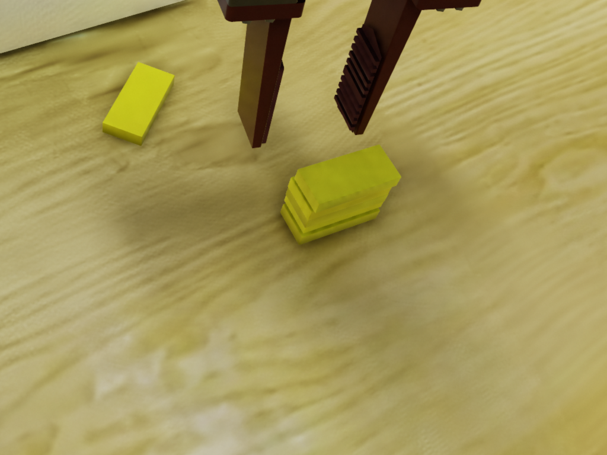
- What's the distance to pixel x=148, y=324 from the camera position? Round it.
- 31 centimeters
- Calculate the distance from the yellow domino located at x=348, y=173 to pixel x=460, y=118. Round it.
- 12 centimeters
- What is the depth value of the yellow domino located at x=348, y=173? Round it.
- 33 centimeters
- Which is closer: pixel x=155, y=371, pixel x=127, y=167?
- pixel x=155, y=371
- Guess how far pixel x=456, y=335 is from the lens. Round it.
- 34 centimeters
- Tell me the distance between the camera and pixel x=460, y=118. Round it.
- 42 centimeters
- Need the farther of pixel x=328, y=194 and pixel x=534, y=239 from the camera.
- pixel x=534, y=239
